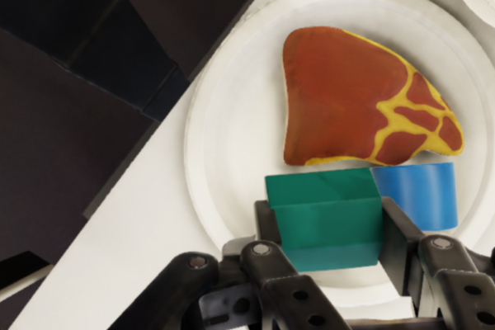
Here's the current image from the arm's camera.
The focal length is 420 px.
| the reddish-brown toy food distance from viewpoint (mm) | 194 |
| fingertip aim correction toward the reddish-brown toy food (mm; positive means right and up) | [+17, +36] |
